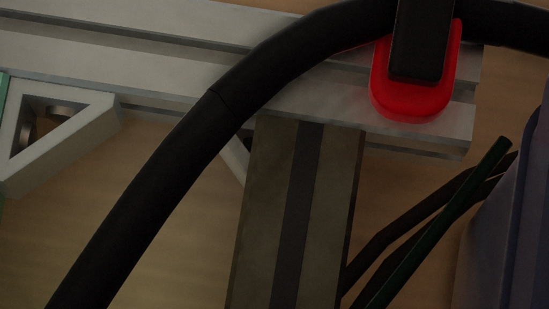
Input: I want to know how far pixel (1, 136) is from the camera.
Output: Roughly 491 mm from the viewpoint.
Input: I want to know how far pixel (149, 276) is from the camera.
Output: Roughly 516 mm from the viewpoint.
Input: I want to know how far pixel (442, 190) is from the camera.
Output: Roughly 505 mm from the viewpoint.
Input: I want to know how far pixel (244, 255) is from the camera.
Output: Roughly 479 mm from the viewpoint.
Input: I want to know how far pixel (452, 16) is from the camera.
Output: Roughly 482 mm from the viewpoint.
